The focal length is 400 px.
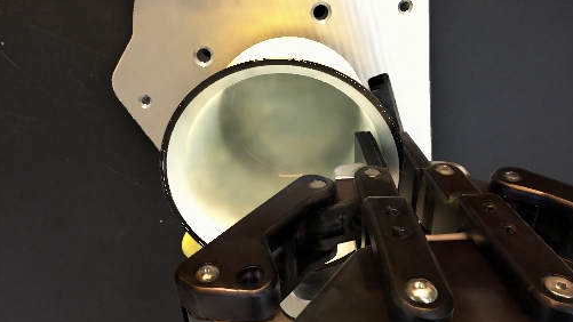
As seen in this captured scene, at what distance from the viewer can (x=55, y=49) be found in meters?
0.245

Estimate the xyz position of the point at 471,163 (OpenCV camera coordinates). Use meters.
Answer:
(0.131, 0.002, 0.278)

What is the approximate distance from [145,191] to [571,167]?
0.999 ft

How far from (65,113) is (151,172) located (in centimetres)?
6.7

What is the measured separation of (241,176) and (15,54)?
16.4 cm

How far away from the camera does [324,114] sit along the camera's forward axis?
22.4 centimetres

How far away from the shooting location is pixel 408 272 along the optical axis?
0.260 ft

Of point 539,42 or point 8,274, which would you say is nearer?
point 539,42

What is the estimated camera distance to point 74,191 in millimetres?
287

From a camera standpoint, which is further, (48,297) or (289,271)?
(48,297)

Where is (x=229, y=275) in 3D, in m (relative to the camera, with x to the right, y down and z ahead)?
(-0.013, 0.025, 0.088)

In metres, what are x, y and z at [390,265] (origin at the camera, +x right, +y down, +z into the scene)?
(0.021, 0.022, 0.081)

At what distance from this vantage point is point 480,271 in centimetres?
8.8

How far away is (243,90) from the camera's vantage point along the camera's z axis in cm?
22.1

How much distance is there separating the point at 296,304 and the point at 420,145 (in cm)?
15.4

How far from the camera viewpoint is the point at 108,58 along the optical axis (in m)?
0.248

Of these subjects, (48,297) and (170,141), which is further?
(48,297)

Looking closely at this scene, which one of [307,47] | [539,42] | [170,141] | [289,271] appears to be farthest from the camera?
[539,42]

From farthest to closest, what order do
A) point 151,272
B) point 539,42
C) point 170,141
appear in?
point 151,272
point 539,42
point 170,141

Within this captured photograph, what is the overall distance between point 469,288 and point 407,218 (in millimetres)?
20

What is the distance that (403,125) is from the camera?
245mm

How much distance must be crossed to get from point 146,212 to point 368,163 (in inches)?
8.18

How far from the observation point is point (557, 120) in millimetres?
265
